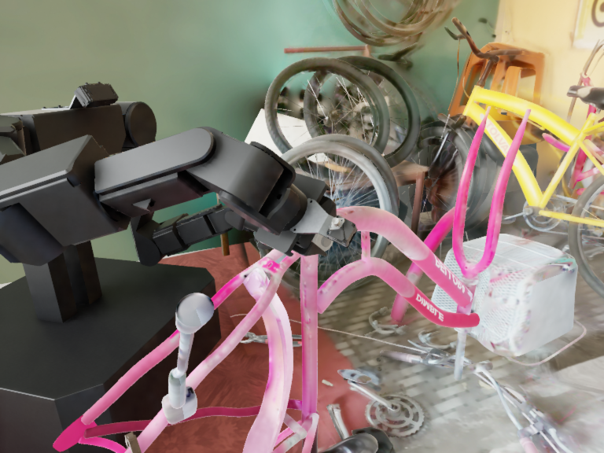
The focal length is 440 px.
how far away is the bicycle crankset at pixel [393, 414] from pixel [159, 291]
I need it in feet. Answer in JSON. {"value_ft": 2.3}
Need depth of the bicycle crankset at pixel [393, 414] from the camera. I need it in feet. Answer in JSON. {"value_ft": 3.5}
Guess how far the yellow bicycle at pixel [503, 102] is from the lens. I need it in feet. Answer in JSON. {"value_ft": 5.8}
